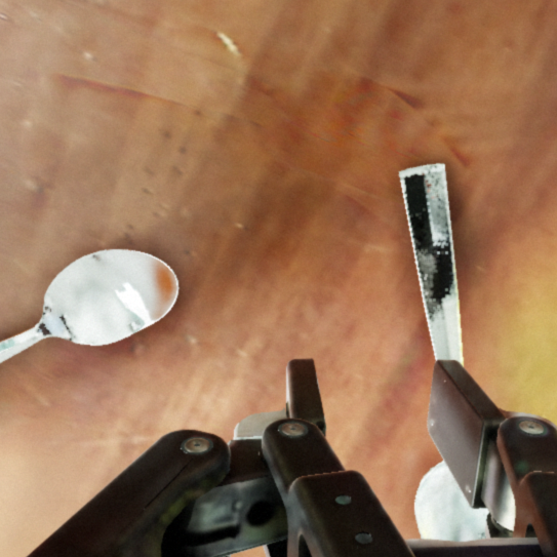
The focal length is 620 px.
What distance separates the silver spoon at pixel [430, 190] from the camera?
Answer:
I'd say 7.9 inches.
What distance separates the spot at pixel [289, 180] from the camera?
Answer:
I'd say 8.0 inches.
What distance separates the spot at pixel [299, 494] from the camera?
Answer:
I'd say 3.7 inches.
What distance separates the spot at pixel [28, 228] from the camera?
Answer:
I'd say 8.2 inches.
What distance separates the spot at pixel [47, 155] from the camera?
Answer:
I'd say 7.9 inches.
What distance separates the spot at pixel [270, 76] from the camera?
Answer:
I'd say 7.7 inches.
